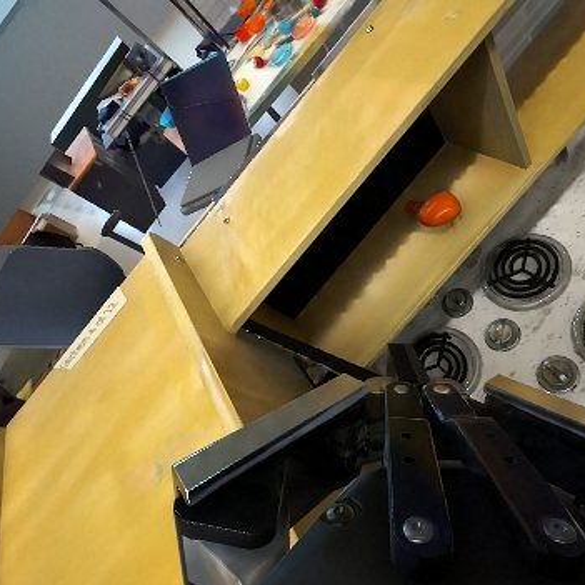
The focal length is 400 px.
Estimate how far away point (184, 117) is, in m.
1.14
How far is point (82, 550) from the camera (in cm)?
27.3
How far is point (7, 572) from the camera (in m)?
0.31
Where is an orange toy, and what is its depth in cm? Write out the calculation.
Position in the image: (442, 204)
Opposite edges: (416, 215), (459, 204)
Apparent span = sqrt((459 - 416)^2 + (215 - 204)^2) = 44 px
Real span: about 4.7 cm
Distance = focal length * real span / apparent span = 400 * 4.7 / 44 = 42.7 cm
